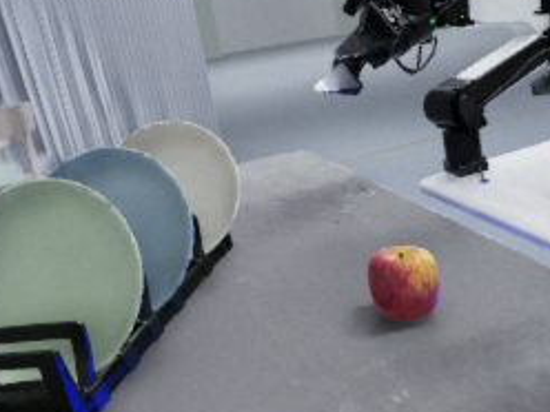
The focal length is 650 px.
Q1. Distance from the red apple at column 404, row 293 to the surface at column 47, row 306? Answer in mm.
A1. 337

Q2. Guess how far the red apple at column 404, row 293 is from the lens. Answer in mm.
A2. 605

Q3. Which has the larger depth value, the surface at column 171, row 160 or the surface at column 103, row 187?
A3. surface at column 171, row 160

